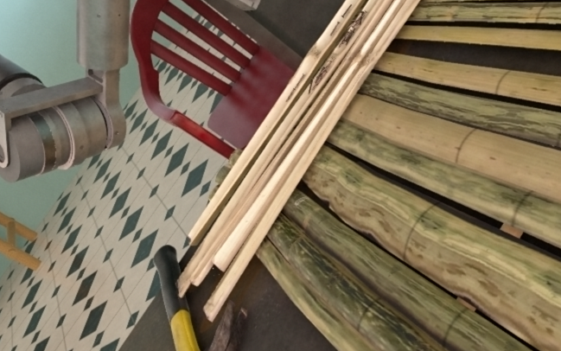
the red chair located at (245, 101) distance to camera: 73 in
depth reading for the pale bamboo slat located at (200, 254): 35 in
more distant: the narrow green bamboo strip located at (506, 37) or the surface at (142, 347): the surface at (142, 347)
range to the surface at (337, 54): 36 in
